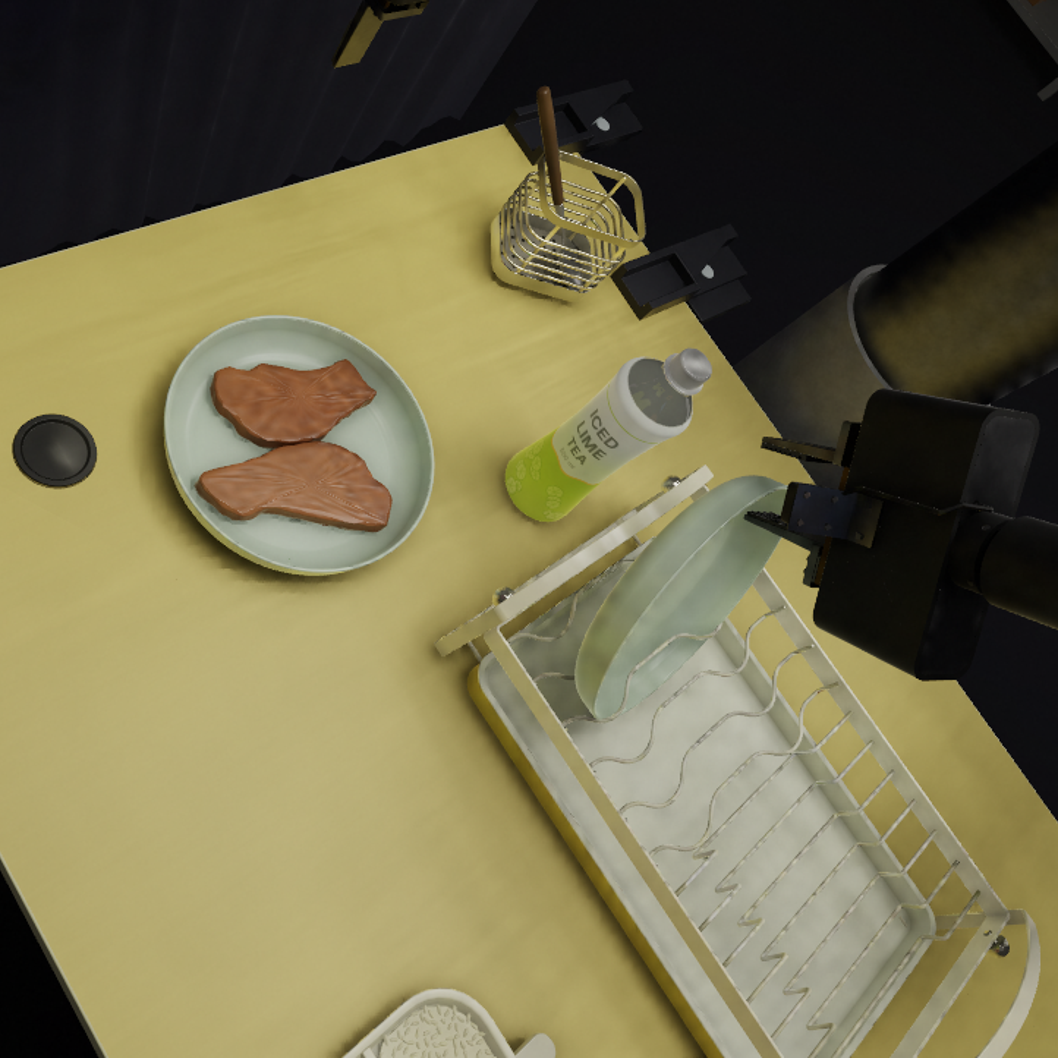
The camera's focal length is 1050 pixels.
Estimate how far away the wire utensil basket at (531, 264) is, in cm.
93.3
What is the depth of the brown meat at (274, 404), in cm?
82.1
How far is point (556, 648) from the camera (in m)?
0.798
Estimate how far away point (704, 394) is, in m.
0.989
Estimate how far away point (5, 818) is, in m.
0.609
